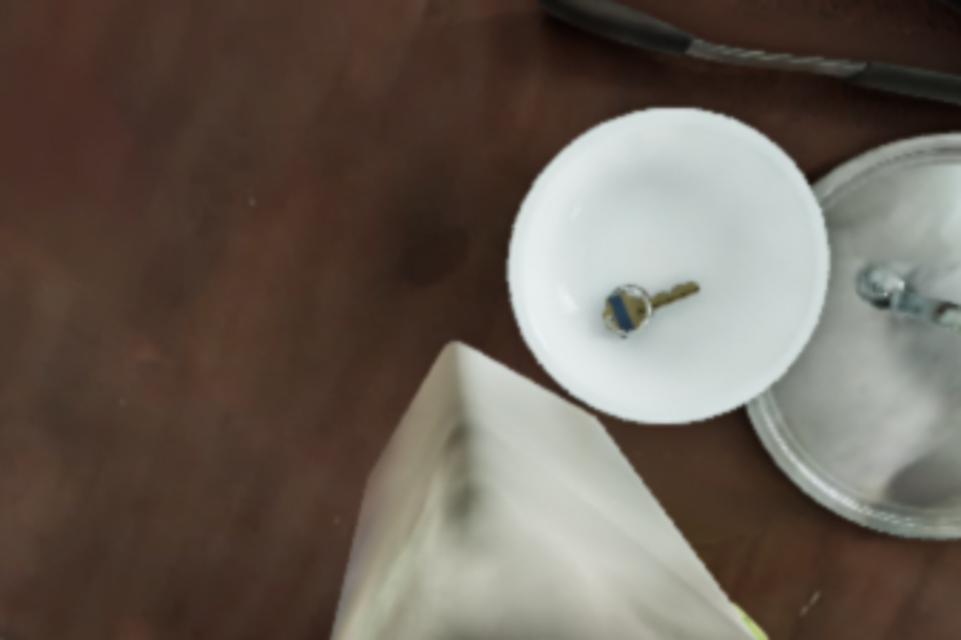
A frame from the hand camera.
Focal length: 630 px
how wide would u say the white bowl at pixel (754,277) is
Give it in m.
0.135
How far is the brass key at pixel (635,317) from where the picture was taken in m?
0.301
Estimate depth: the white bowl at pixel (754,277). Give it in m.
0.293
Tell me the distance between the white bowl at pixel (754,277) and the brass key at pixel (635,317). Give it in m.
0.057
